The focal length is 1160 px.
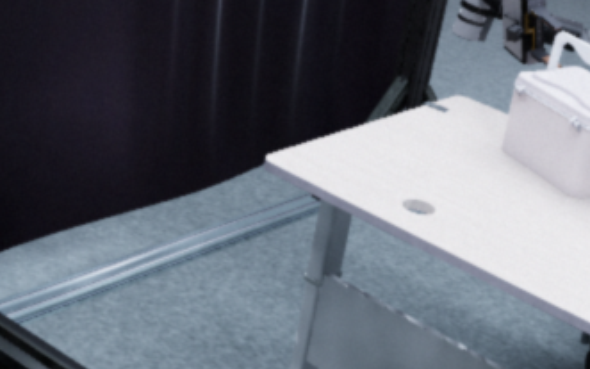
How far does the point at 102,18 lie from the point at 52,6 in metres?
0.146

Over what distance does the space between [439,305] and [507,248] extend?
3.676 feet

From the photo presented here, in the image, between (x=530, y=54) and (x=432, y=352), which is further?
(x=530, y=54)

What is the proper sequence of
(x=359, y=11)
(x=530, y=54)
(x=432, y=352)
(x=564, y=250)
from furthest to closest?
(x=359, y=11) → (x=530, y=54) → (x=432, y=352) → (x=564, y=250)

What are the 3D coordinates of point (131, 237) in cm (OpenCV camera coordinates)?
(-39.1, 12.7, 283.5)

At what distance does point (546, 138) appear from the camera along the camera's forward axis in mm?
1914

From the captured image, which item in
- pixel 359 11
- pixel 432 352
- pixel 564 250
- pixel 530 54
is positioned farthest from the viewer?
pixel 359 11

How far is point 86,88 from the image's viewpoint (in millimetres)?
2753

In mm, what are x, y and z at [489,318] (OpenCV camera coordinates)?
(462, 319, 2759)

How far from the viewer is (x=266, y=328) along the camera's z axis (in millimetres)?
2562

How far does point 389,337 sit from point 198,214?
113.3 centimetres

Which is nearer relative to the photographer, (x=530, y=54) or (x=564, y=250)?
(x=564, y=250)

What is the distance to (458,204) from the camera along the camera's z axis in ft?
5.864

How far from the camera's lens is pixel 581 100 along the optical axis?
186.5cm

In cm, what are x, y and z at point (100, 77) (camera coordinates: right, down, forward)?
(-45.7, -25.3, 277.6)

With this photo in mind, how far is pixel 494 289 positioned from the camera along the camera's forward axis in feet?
9.491

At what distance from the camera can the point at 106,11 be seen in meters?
2.726

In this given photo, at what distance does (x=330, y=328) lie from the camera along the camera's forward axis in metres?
2.040

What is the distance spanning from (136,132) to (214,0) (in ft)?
1.278

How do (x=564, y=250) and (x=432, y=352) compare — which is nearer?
(x=564, y=250)

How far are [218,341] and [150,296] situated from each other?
0.700 feet

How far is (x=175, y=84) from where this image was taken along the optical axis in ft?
9.669

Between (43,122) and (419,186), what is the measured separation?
1.167 metres
